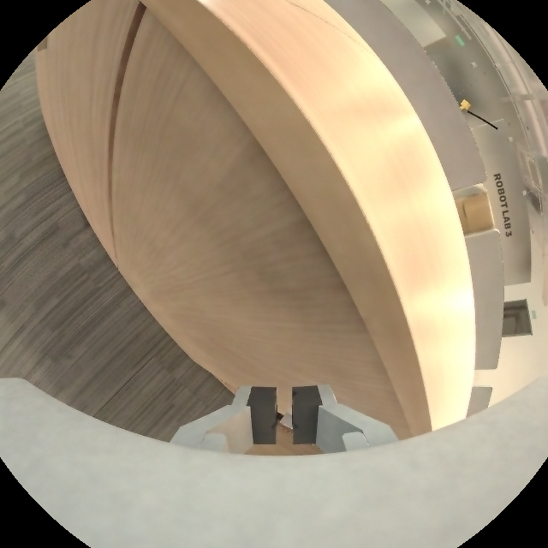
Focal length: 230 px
Work out how far the point at [485, 235] is from the camera's viewpoint. -> 76.4 centimeters.
Which object lies further away from the lens, the point at [128, 175] or the point at [178, 294]? -> The point at [178, 294].
Pick the farther one: the point at [86, 359] or the point at [407, 168]. -> The point at [86, 359].
Tell me the distance from the viewpoint to the point at [354, 82]. -> 8.2 centimeters.
So how far away from us is the point at [105, 144] in this picture? -> 13.6 centimeters.
